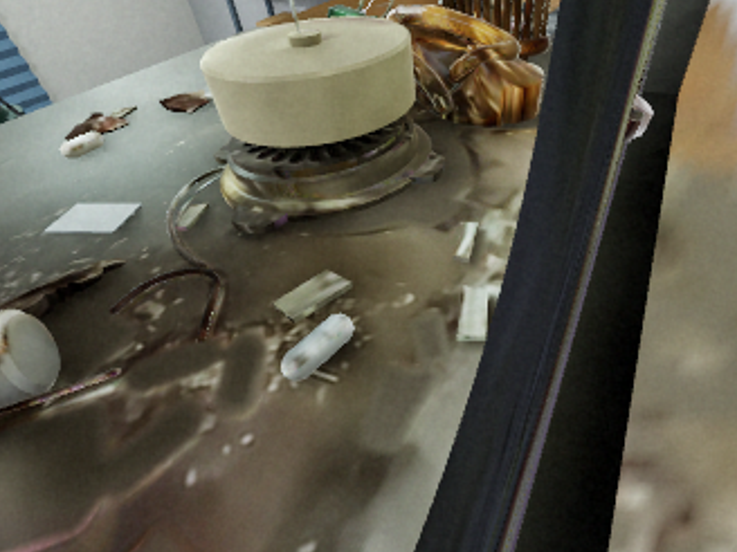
### What is the distance between the camera and the spot at pixel (472, 207)?
About 7.7 in.

### Please tell me whether the spot at pixel (340, 526) or the cream-white cylinder near (322, 79) is farther from the camera.
I think the cream-white cylinder near (322, 79).

### The spot at pixel (376, 452) and the spot at pixel (149, 113): which of them is farther from the lens?
The spot at pixel (149, 113) sits farther back.

